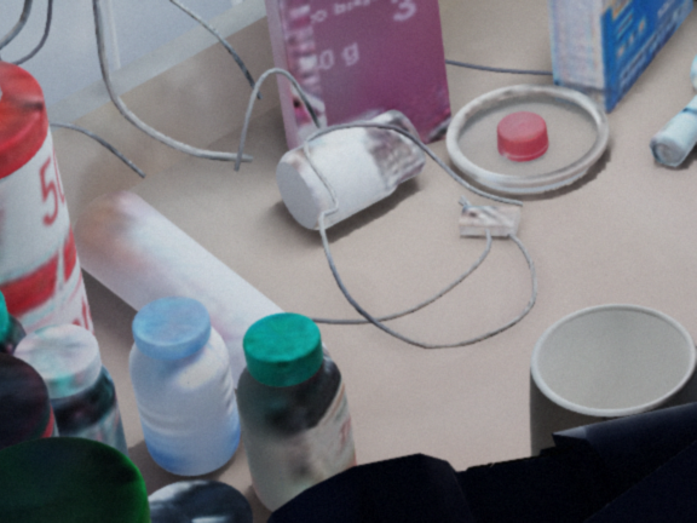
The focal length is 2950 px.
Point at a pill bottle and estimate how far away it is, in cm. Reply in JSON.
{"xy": [172, 421], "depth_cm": 161.0}
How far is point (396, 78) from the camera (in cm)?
180.4
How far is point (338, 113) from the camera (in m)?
1.807
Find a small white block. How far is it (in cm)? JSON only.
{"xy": [497, 218], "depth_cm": 175.9}
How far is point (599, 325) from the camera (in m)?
1.559
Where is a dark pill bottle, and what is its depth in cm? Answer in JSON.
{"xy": [282, 465], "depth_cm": 157.1}
